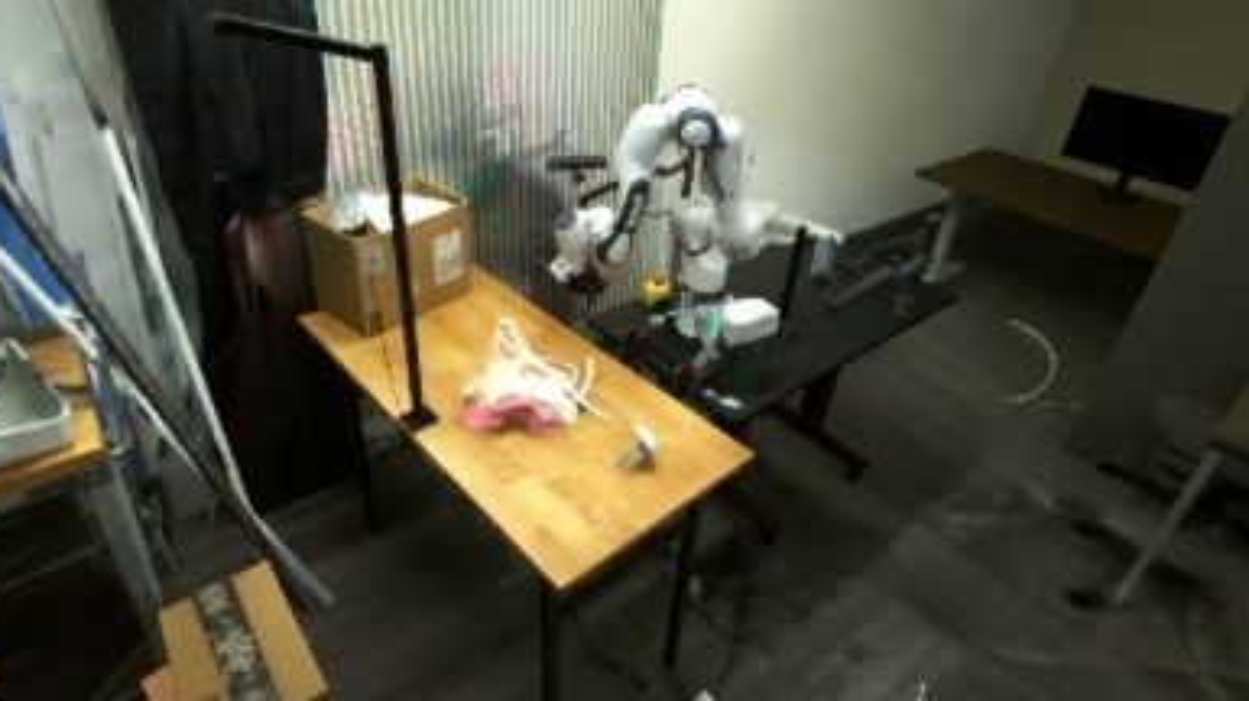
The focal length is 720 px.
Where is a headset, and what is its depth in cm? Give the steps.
Position in the image: (725, 342)
Endpoints: (697, 334), (778, 319)
Size in pixels = sqrt((778 - 697)**2 + (334 - 319)**2) = 82 px
Actual size ~ 21.9 cm
Distance = focal length * actual size / size in pixels = 720 * 21.9 / 82 = 192.3 cm
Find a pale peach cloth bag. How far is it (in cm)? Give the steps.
Position in the image: (501, 355)
Endpoints: (476, 403), (530, 353)
Size in pixels = sqrt((530 - 476)**2 + (403 - 353)**2) = 74 px
Actual size ~ 18.4 cm
Distance = focal length * actual size / size in pixels = 720 * 18.4 / 74 = 179.0 cm
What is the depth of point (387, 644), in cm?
220.3
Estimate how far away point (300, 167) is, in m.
2.139
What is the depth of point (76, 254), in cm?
196.8
